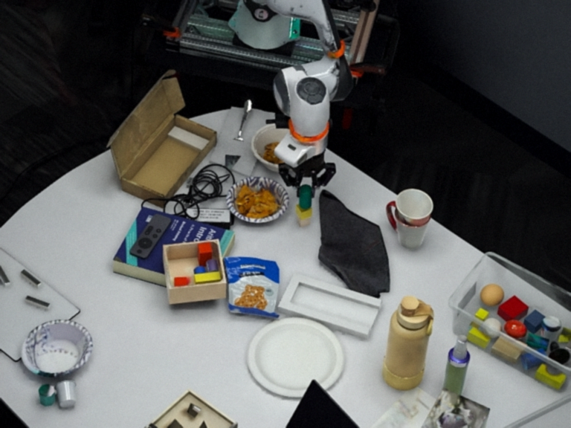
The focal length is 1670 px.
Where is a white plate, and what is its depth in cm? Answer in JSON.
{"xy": [313, 353], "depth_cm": 381.8}
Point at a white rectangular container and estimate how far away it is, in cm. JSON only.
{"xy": [331, 310], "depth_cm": 389.2}
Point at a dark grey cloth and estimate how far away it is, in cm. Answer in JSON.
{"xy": [355, 256], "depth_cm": 399.7}
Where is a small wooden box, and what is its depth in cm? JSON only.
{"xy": [183, 261], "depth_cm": 392.0}
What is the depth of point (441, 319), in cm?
390.4
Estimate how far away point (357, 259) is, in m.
3.991
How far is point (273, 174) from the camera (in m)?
4.191
